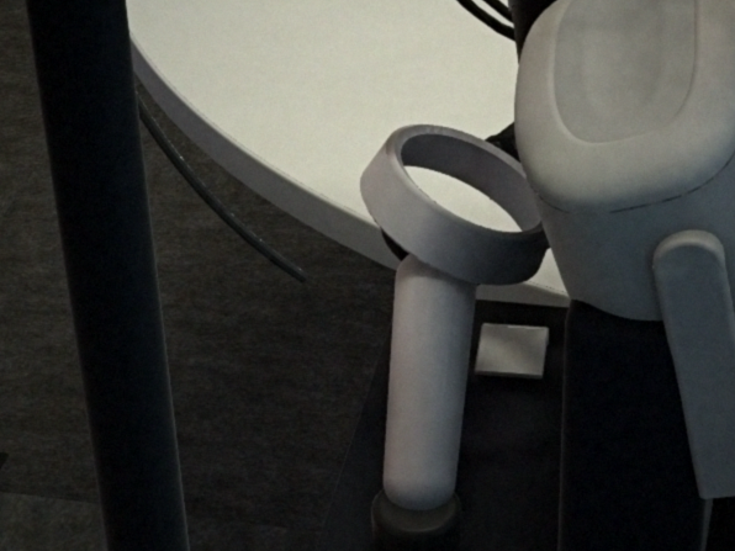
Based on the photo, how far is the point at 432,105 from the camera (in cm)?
135.1

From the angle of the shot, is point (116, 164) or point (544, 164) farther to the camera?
point (544, 164)

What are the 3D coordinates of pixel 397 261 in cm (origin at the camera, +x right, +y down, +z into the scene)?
(1.9, -0.9, 123.2)

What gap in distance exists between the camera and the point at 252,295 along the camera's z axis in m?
2.421

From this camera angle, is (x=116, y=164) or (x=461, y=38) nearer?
(x=116, y=164)

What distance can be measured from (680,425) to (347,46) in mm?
751

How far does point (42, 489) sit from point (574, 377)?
4.877 ft

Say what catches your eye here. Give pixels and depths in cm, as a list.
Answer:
- controller (424, 321): 81.7 cm

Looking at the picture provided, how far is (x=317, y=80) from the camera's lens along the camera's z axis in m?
1.385

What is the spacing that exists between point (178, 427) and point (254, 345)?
0.558 feet

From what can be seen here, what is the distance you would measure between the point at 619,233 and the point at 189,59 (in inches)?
30.61

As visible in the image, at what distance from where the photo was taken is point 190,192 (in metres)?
2.621

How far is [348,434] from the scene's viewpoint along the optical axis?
219.2 cm

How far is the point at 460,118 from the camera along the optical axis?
1.334m

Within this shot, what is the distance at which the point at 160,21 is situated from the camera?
1468mm

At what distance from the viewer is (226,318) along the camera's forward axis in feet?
7.814

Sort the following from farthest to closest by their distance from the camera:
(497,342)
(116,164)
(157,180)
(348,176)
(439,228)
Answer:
(157,180) → (348,176) → (497,342) → (439,228) → (116,164)

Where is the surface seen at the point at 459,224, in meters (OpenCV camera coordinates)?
(0.038, -0.021, 0.807)
